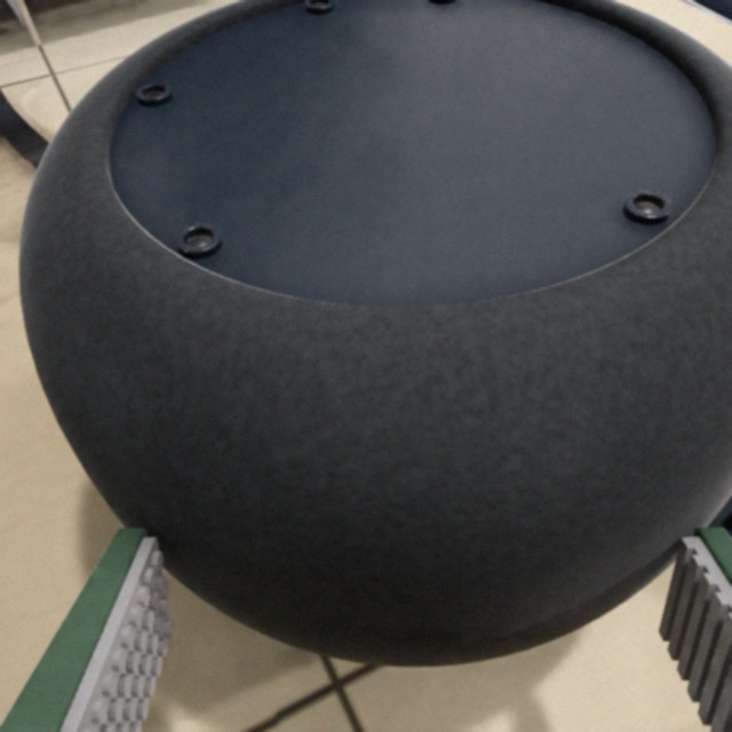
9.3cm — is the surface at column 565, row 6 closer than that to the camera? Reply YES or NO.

NO.

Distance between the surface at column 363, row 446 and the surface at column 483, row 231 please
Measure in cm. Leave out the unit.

4.0

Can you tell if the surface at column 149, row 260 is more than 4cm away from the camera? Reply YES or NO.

YES.

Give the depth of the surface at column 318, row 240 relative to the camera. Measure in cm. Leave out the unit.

11.0

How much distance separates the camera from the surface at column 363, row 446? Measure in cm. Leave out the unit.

9.3

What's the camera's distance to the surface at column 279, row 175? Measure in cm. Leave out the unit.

12.2

